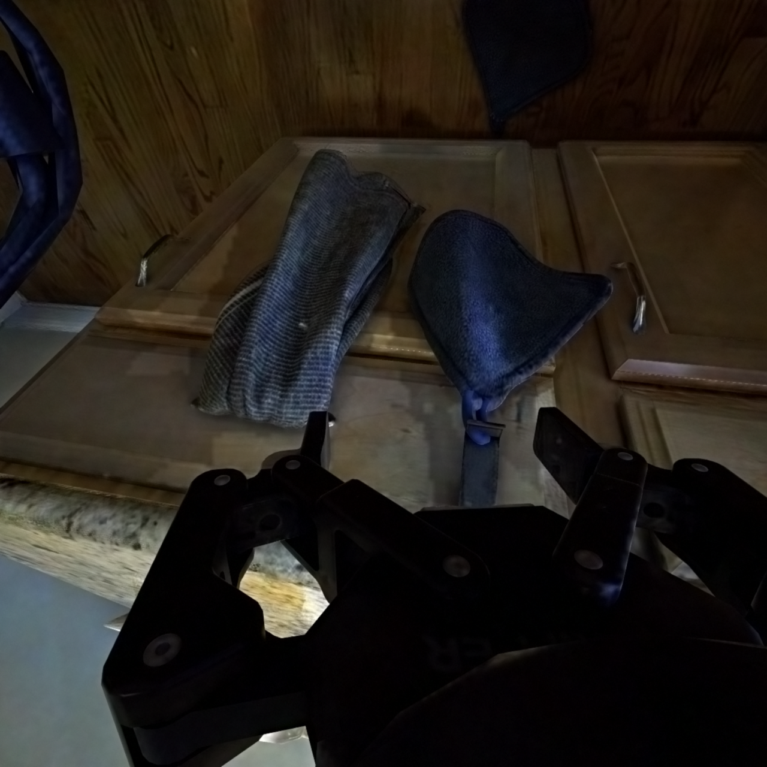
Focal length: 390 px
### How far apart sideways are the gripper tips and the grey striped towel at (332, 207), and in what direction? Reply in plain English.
Probably 5.7 centimeters left.

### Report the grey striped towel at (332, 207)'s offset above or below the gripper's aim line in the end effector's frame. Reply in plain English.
Move 10.6 centimeters up.

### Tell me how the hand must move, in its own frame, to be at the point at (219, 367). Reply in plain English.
In the end effector's frame, the offset from the fingertips to the point at (219, 367) is 14.1 centimeters left, 2.0 centimeters down and 14.4 centimeters forward.

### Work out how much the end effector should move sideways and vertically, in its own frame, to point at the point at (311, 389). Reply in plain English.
The gripper should go 6.7 centimeters left and 3.2 centimeters down.

